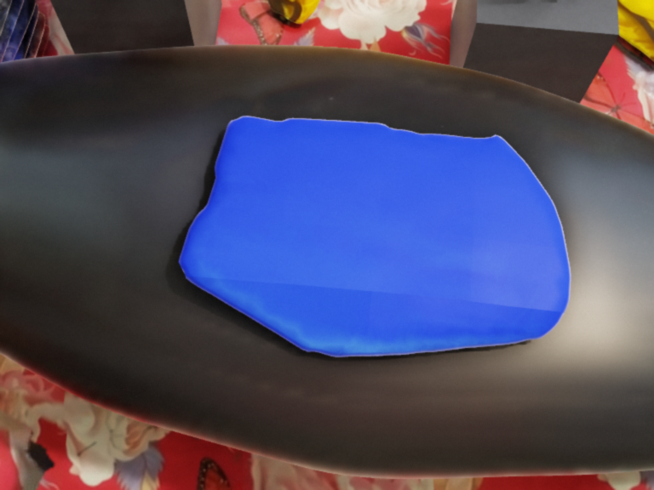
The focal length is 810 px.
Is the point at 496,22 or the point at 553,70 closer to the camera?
the point at 496,22

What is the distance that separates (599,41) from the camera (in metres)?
0.810

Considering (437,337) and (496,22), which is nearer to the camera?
(437,337)

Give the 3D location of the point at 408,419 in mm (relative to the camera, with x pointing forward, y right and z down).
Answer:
(590, 59, 127)

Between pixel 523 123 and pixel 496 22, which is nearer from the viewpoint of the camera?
pixel 523 123

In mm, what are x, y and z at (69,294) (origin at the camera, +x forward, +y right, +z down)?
(624, -198, 38)

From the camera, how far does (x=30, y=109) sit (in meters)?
0.669

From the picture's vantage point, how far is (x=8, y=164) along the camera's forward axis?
647mm

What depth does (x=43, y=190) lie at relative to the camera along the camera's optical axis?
63.9 centimetres

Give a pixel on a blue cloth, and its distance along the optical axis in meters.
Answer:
[488, 275], 0.577 meters

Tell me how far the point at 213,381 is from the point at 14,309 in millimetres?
169

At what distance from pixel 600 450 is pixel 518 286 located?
0.470 feet

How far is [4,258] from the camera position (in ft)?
2.071

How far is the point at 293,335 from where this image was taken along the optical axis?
57.9 cm

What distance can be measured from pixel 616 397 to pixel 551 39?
15.18 inches

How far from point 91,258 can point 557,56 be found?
51.3cm

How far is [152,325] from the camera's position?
2.013ft

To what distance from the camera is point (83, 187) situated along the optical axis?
0.638 metres
